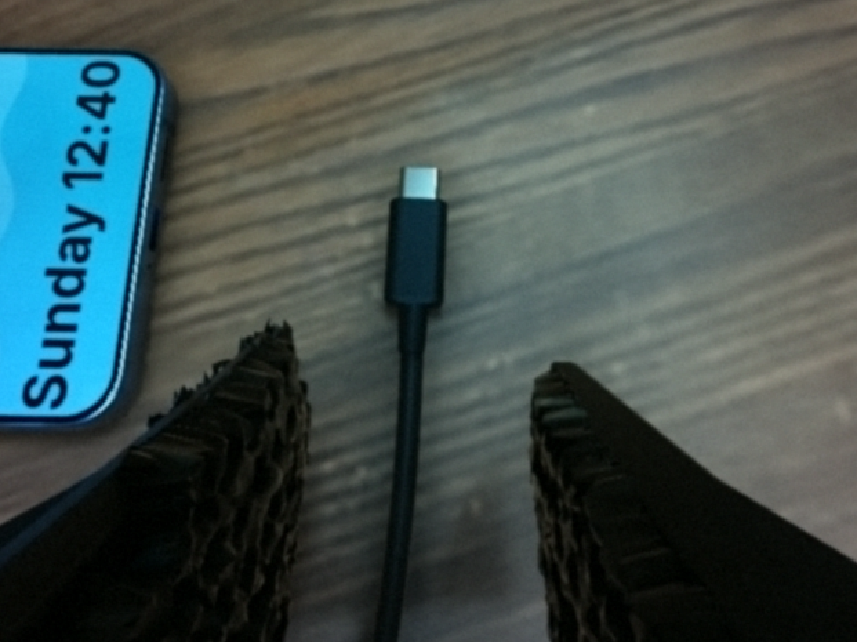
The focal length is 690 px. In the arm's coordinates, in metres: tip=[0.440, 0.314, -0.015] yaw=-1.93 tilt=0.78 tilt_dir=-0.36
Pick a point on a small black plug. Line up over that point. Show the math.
Small black plug: pixel (422, 206)
Going straight down, the gripper lands at: (439, 416)
Error right in the image ≈ -0.003 m
Error up in the image ≈ 0.039 m
Image right, in the arm's axes = (cos(yaw), sin(yaw)) = (cos(-1.93), sin(-1.93)) = (-0.352, -0.936)
Image up, in the arm's axes = (-sin(yaw), cos(yaw)) = (0.936, -0.352)
Move = error right × image right + error up × image up = -0.003 × (-0.352, -0.936) + 0.039 × (0.936, -0.352) = (0.038, -0.011) m
New position = tip + move = (0.440, 0.314) + (0.038, -0.011) = (0.478, 0.303) m
Length of the move = √(0.038² + (-0.011)²) = 0.040 m
Lined up to begin with (within 0.02 m)? 0.040 ≥ 0.02, so no
